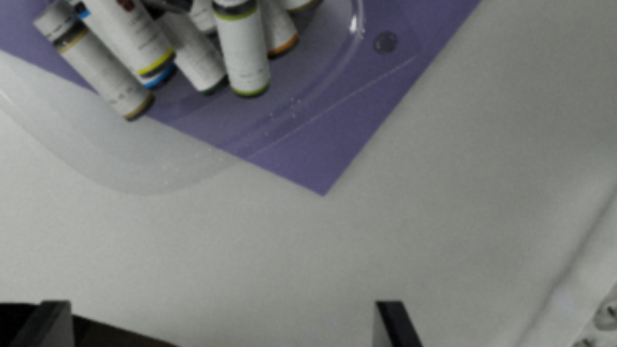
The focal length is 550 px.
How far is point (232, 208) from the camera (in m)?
0.407
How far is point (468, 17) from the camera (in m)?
0.344
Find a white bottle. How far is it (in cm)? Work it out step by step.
Position in the image: (243, 75)
Opposite edges: (222, 50), (265, 43)
Size in pixels = √((265 − 222)² + (50 − 43)²) = 44 px
Actual size ≈ 2.3 cm
Depth = focal length × actual size / size in pixels = 550 × 2.3 / 44 = 28.8 cm
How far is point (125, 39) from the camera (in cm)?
28.3
